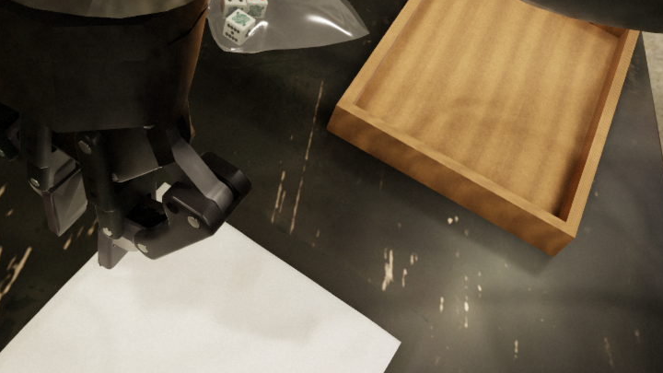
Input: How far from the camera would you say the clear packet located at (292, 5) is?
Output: about 51.6cm
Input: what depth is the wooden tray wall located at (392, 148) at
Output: about 46.7cm
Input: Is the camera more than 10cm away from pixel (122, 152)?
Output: yes
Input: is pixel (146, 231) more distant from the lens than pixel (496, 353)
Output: no
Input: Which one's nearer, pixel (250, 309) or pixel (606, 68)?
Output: pixel (250, 309)
